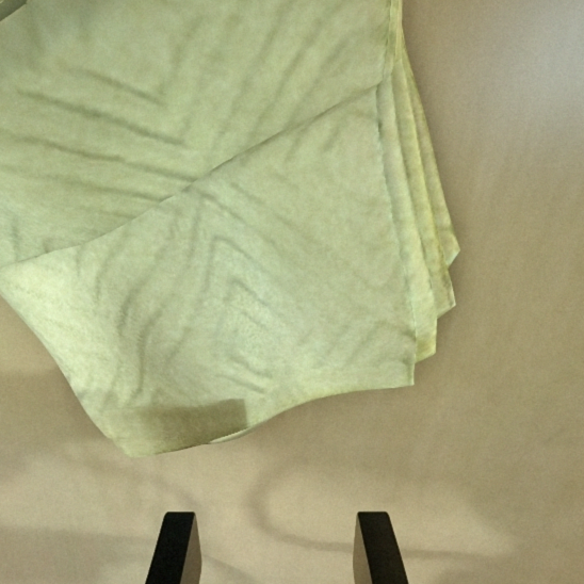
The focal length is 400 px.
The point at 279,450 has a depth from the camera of twenty-one centimetres.
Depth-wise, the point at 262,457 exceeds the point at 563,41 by eight centimetres.
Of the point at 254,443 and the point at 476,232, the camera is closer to the point at 476,232.
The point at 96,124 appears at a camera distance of nine centimetres.
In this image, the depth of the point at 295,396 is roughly sixteen centimetres.
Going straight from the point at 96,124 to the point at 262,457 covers eighteen centimetres.
